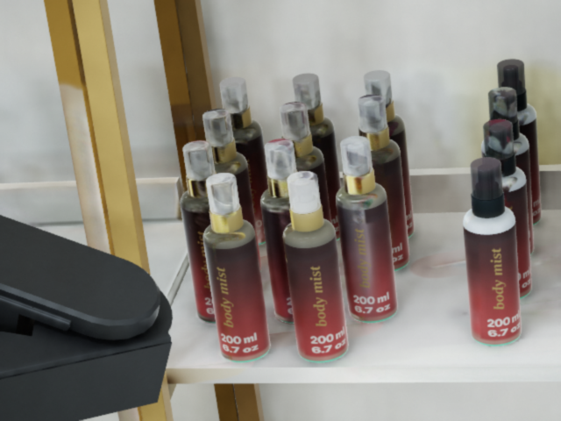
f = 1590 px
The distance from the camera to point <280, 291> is 5.0 feet.
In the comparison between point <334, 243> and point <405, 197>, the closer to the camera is point <334, 243>.
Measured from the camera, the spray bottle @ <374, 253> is 4.9 feet away.
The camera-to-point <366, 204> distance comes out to 4.8 feet.
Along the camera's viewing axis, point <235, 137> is 5.4 feet out.
